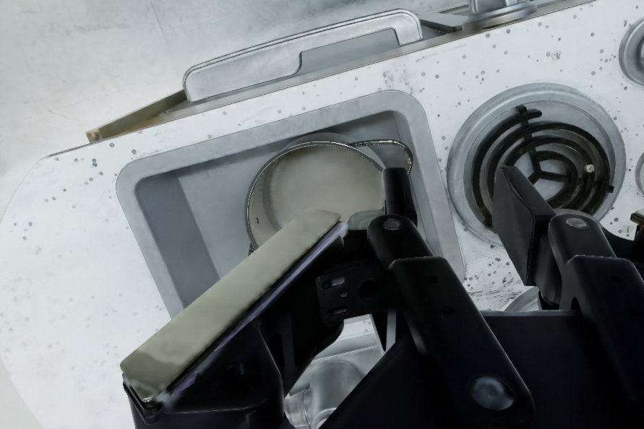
To center the surface at (603,43) on the tool axis, the gripper moves 0.150 m to the right and 0.012 m up.
According to the wrist camera, the surface at (203,207) sits relative to the claw's center line at 0.151 m down.
Measured from the fingertips, the surface at (196,174) is 0.353 m away.
Laterally, the surface at (203,207) lies away from the gripper tips by 0.173 m to the left.
